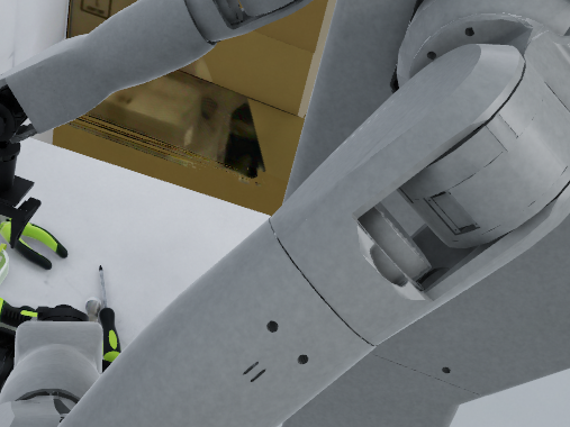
Query: Of the two, the surface at [341, 129] and the surface at [559, 88], which one is farther back? Use a full sentence.
Result: Of the surface at [341, 129] and the surface at [559, 88], the one sitting further away is the surface at [341, 129].
Query: Estimate depth: the surface at [21, 382]. (Unit: inches) Use a full sentence.
Result: The z-distance from the camera to the surface at [21, 382] is 38.3 inches.
Query: What's the distance from my viewpoint to the surface at [100, 14] in inches? Use a full sentence.
Result: The estimated depth of the surface at [100, 14] from the camera is 91.9 inches.
Query: What depth would a depth sensor at the camera report for the surface at [50, 364] in inches? Use a full sentence.
Result: The surface at [50, 364] appears at a camera distance of 39.5 inches.
Query: Depth of the surface at [267, 227] from the viewer in inches? Use a full sentence.
Result: Along the camera's viewing axis, the surface at [267, 227] is 29.4 inches out.
Query: Could you estimate how far the surface at [441, 112] is from the camera in inches? Use a full sentence.
Result: The distance from the camera to the surface at [441, 112] comes out to 27.2 inches.
Query: How far do you reckon the surface at [441, 112] is from the surface at [267, 227] in inches? Use a full sentence.
Result: Taking depth into account, the surface at [441, 112] and the surface at [267, 227] are 5.6 inches apart.
